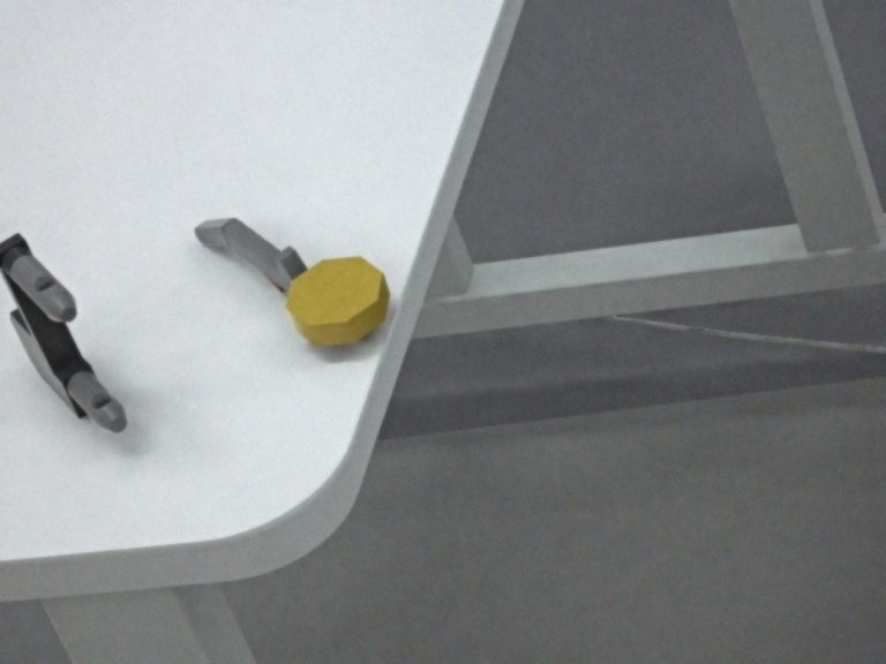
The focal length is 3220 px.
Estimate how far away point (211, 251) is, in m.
1.00
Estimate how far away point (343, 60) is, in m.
1.07
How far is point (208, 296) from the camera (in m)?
0.98
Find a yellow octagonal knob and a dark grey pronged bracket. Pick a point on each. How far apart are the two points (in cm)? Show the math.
Yellow octagonal knob: at (353, 284), depth ≈ 93.7 cm
Dark grey pronged bracket: at (57, 354), depth ≈ 94.7 cm
Offset in the image plane ≈ 9.0 cm
Depth offset = 94.7 − 93.7 = 1.0 cm
Straight-line distance = √(offset in the image plane² + depth offset²) = √(9.0² + 1.0²) = 9.1 cm
